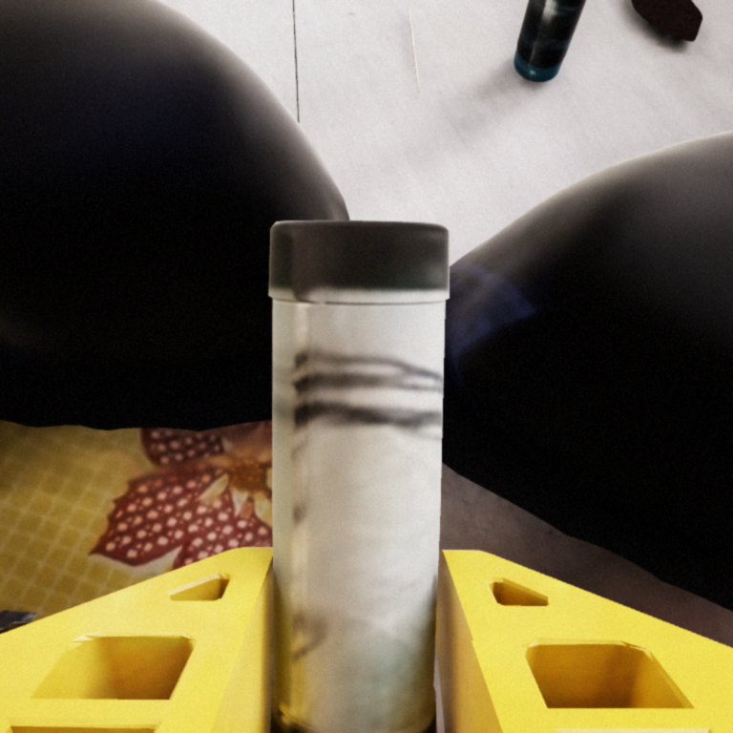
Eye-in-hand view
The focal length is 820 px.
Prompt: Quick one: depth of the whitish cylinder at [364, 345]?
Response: About 78 millimeters

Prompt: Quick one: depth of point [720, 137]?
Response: About 181 millimeters

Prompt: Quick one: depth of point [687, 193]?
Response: About 157 millimeters

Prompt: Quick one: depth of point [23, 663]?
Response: About 68 millimeters

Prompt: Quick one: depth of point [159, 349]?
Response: About 179 millimeters

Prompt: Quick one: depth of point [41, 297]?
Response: About 166 millimeters

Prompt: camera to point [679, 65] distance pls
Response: About 262 millimeters

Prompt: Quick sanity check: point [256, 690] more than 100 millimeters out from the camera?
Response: Nope

